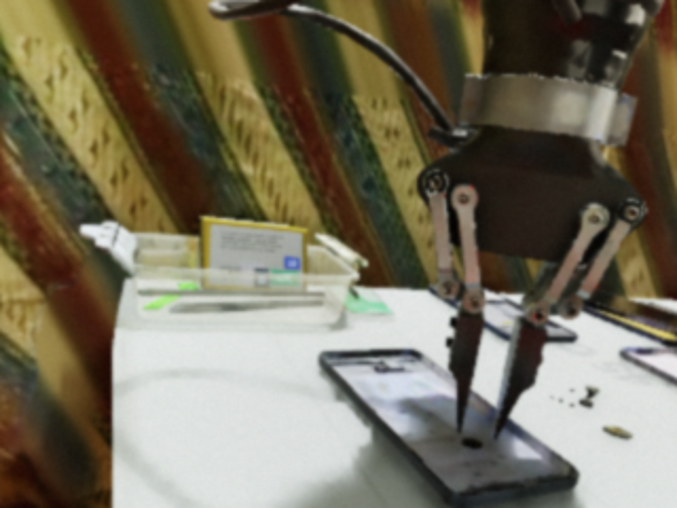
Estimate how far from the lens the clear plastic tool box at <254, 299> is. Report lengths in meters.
0.414 meters

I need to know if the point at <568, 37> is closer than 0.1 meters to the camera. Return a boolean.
false

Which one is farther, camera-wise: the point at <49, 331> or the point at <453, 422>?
the point at <49, 331>

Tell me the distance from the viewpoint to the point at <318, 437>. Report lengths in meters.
0.270 meters

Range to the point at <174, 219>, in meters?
0.504 meters

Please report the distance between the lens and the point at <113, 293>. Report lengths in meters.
0.496 meters

